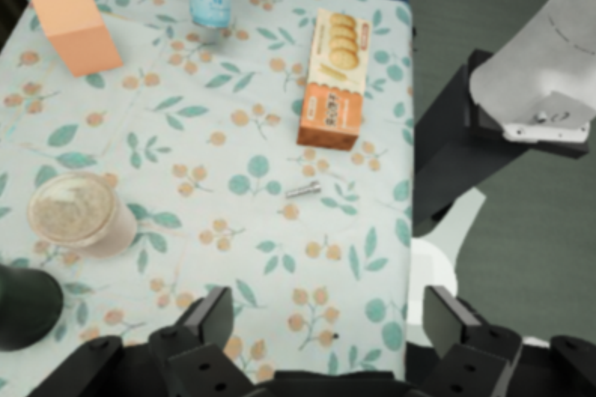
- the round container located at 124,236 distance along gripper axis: 21.6 centimeters
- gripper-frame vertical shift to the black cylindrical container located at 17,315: down: 7.9 centimeters
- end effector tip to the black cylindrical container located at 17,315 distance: 32.3 centimeters
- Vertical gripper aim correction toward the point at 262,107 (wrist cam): up
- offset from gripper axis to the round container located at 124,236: left: 22.7 centimeters, down: 2.4 centimeters
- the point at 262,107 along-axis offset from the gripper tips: 37.9 centimeters
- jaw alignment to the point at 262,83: left: 9.1 centimeters, up: 18.0 centimeters
